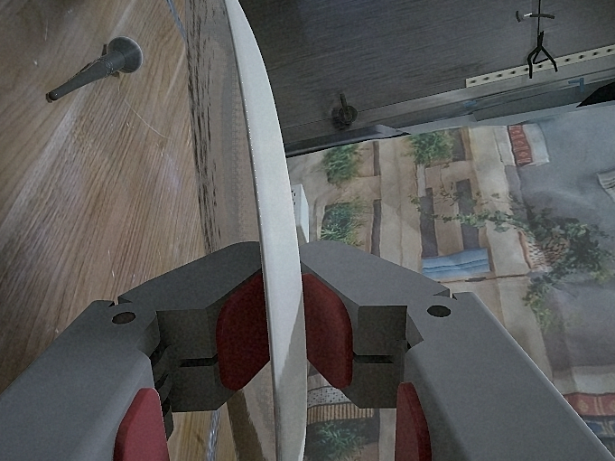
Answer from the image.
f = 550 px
The camera sees the white dish at x=239, y=125 at a depth of 0.246 m.
The black makeup brush at x=122, y=46 is at a depth of 0.537 m.
Measured from the camera, the closer of point x=287, y=221 and point x=214, y=198 is point x=287, y=221.
